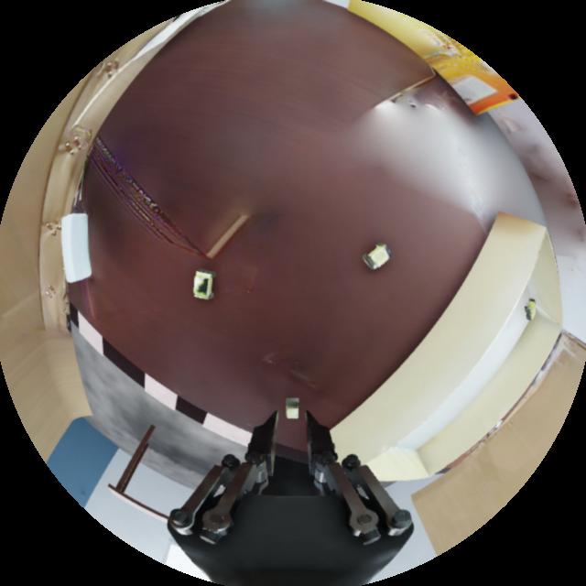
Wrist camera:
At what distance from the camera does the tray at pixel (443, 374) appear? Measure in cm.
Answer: The tray at pixel (443, 374) sits about 10.3 cm away.
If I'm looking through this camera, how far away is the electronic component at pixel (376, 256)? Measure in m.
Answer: Roughly 0.112 m.
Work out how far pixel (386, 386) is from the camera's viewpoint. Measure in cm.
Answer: About 14.2 cm from the camera.
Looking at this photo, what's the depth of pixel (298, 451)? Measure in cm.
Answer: I'd say 18.7 cm.
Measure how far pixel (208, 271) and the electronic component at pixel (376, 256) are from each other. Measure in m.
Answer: About 0.102 m.
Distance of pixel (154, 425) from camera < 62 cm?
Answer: no
